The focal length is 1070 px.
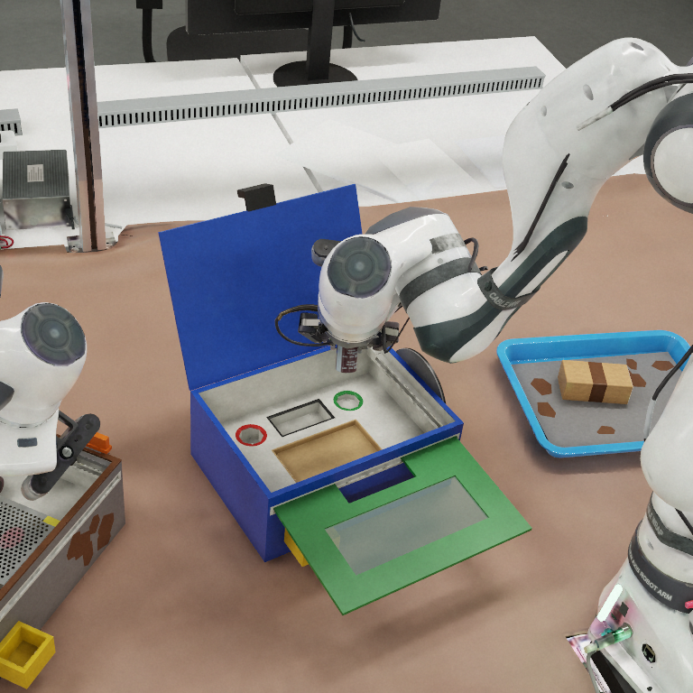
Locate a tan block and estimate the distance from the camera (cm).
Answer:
(579, 383), 165.2 cm

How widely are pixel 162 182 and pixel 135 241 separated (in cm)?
24.0

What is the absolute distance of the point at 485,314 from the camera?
1.163 meters

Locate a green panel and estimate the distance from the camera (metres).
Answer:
(448, 523), 1.351 metres

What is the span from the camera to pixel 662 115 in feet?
3.002

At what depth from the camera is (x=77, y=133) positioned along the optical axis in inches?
68.07

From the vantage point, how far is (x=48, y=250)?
1867 mm

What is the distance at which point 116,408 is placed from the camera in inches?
62.48

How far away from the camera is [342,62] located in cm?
259.2

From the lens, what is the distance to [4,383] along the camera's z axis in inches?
41.87

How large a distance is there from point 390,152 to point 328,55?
0.342m

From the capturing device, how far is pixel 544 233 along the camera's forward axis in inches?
42.52

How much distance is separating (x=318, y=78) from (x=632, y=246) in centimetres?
86.3

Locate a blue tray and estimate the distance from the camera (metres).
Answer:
(672,340), 1.789 metres

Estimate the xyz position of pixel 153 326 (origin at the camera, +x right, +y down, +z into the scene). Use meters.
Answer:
(-0.313, -0.033, 1.742)

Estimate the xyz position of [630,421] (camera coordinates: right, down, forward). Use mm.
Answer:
(435, 116, 1647)

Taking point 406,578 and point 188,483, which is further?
point 188,483

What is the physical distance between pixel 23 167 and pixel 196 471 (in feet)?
2.586

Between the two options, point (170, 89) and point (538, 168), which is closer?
point (538, 168)

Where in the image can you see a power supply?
(26,190)

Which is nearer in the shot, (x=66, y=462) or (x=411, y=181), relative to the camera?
(x=66, y=462)
